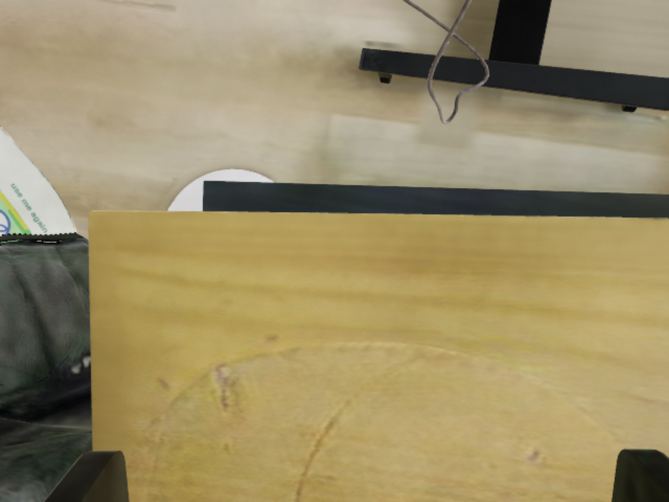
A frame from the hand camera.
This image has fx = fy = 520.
I wonder if the surface at (284, 166) is further away from the camera than the surface at (466, 378). Return a boolean.
Answer: True
I wonder if the surface at (232, 187) is further away from the camera than the surface at (484, 182). Return a boolean.
Answer: False
I wonder if the surface at (432, 473) is further away from the camera than the surface at (614, 61). Return a boolean.
Answer: False
How far back from the lens is the surface at (302, 385) (inches)?
Answer: Along the camera's viewing axis, the surface at (302, 385) is 11.2 in out.
The surface at (466, 378) to the surface at (484, 182), how far (inches)?
Answer: The Euclidean distance from the surface at (466, 378) to the surface at (484, 182) measures 37.3 in.
Compute the norm of the vector from the surface at (284, 166) to the surface at (614, 61). In inches, please.
Answer: The surface at (614, 61) lies at a distance from the surface at (284, 166) of about 29.5 in.
